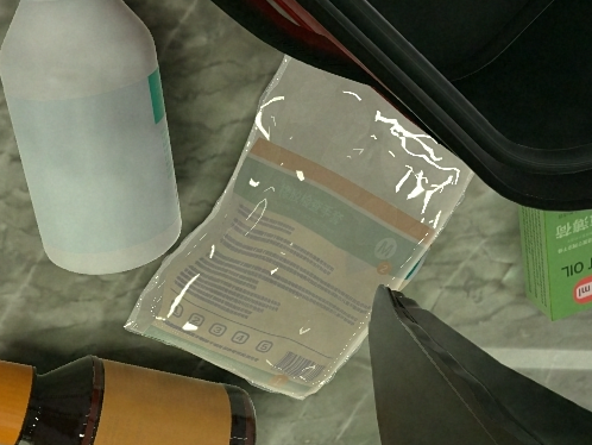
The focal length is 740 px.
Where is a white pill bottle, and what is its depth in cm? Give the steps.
Location: (118, 174)
Edge pixels: (16, 139), (166, 117)
Span in pixels = √((166 − 16)² + (139 − 117)²) = 152 px
Physical span ≈ 4.3 cm
Depth = focal length × physical span / span in pixels = 740 × 4.3 / 152 = 20.9 cm
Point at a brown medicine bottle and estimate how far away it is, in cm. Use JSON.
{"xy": [164, 419], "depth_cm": 25.8}
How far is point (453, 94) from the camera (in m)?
0.167
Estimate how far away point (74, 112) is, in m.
0.195
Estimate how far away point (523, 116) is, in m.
0.220
